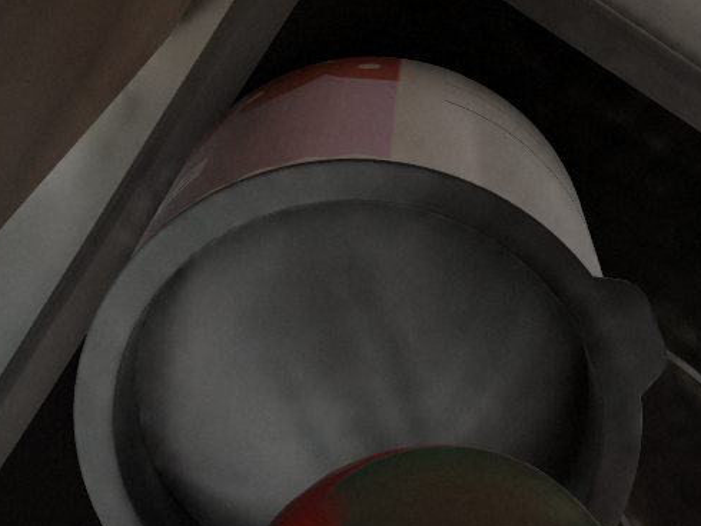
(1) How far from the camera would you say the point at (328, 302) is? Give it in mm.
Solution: 171 mm.
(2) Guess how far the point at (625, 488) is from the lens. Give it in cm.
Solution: 16.5 cm.
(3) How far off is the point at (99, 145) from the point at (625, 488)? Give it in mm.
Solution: 96 mm.
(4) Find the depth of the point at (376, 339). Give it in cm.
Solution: 17.2 cm.
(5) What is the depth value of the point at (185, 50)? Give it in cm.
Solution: 21.1 cm.
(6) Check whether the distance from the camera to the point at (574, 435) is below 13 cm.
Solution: Nope.
